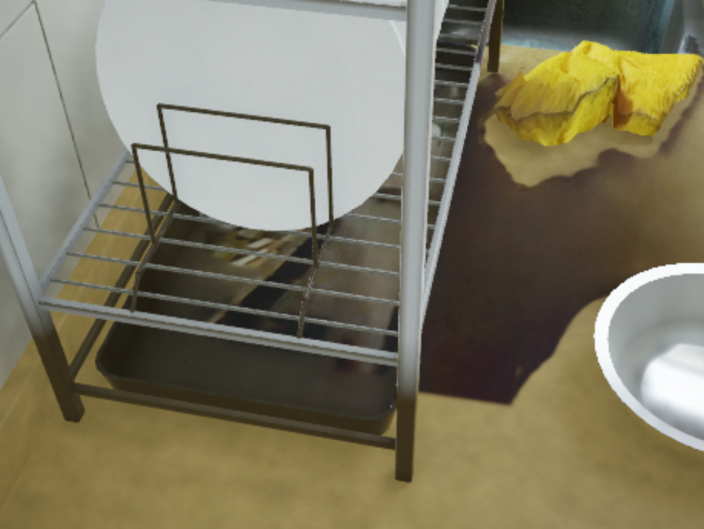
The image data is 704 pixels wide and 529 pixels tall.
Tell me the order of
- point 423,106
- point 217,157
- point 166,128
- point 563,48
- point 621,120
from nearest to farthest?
point 423,106 → point 217,157 → point 166,128 → point 621,120 → point 563,48

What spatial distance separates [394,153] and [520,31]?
0.90 meters

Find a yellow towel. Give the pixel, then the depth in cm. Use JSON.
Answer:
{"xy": [547, 117], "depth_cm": 86.1}

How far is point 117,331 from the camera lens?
0.70 m

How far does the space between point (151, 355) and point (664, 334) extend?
386 mm

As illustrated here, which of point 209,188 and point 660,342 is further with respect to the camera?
point 660,342

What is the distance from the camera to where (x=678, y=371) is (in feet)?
2.28

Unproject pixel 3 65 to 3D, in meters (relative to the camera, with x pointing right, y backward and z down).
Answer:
(-0.213, -0.578, -0.122)

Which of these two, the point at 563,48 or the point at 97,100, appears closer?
the point at 97,100

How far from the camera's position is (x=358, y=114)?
1.897ft

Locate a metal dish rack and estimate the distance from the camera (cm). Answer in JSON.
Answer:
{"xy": [418, 288], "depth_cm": 49.9}

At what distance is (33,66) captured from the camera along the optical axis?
0.61m

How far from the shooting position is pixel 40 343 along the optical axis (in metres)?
0.61

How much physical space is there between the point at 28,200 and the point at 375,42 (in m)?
0.26

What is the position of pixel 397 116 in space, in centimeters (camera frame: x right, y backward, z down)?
(2.7, -56.2, -8.9)

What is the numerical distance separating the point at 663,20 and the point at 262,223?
84.9cm

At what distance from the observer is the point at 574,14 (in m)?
1.38

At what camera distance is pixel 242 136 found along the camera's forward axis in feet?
2.01

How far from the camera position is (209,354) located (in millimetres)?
710
